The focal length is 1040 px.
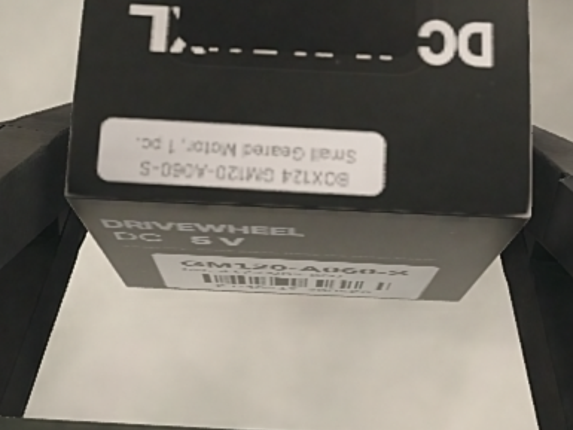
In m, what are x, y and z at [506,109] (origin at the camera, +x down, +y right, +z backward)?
(-0.013, 0.028, -0.131)

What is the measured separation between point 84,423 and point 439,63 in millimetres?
67

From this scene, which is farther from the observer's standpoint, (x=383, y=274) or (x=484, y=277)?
(x=484, y=277)

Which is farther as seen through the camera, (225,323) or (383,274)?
(225,323)

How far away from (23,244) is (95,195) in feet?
0.035

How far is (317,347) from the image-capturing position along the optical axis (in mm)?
223

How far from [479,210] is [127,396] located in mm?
113

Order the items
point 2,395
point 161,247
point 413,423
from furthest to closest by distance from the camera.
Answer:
point 413,423
point 161,247
point 2,395

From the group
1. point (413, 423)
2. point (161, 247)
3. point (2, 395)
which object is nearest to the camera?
point (2, 395)

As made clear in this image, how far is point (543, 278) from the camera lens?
0.141 m

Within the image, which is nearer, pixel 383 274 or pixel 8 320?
pixel 8 320

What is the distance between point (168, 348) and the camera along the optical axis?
22.2 centimetres

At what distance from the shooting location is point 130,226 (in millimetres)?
141

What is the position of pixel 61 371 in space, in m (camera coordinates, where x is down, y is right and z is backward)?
(0.033, -0.047, -0.220)

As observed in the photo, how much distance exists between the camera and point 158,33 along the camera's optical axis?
133 millimetres

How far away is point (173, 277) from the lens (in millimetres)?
171

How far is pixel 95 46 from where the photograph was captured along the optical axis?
133 mm

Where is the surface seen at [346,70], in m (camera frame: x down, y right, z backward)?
(-0.018, 0.008, -0.132)

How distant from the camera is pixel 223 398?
8.63 inches

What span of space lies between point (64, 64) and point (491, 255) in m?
0.121

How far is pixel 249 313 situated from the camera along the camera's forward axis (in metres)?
0.225

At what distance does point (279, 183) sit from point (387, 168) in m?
0.014
